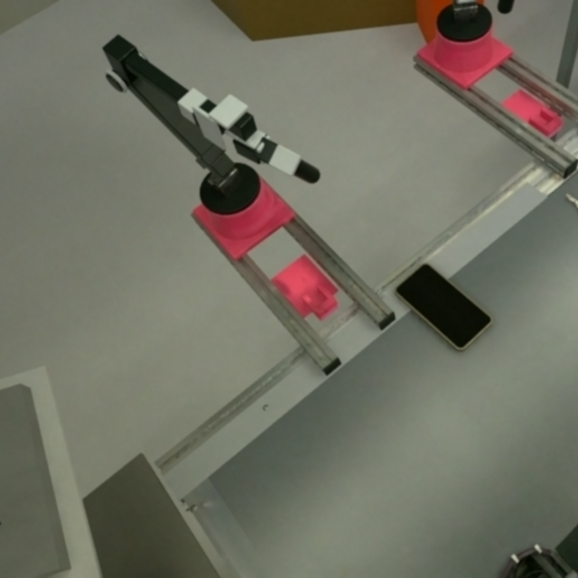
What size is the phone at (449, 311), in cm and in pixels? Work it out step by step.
Physical size ≈ 15.1 cm
Opposite edges: (409, 275), (478, 337)
Apparent size = √((478 − 409)² + (337 − 275)²) = 93 px
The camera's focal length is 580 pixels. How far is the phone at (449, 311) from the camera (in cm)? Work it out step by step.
Depth = focal length × physical size / apparent size = 580 × 15.1 / 93 = 94.2 cm
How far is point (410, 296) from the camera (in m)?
0.923
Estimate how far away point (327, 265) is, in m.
0.949
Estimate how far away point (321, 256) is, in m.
0.957
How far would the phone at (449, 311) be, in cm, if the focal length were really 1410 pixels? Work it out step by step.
Depth = focal length × physical size / apparent size = 1410 × 15.1 / 93 = 228.9 cm
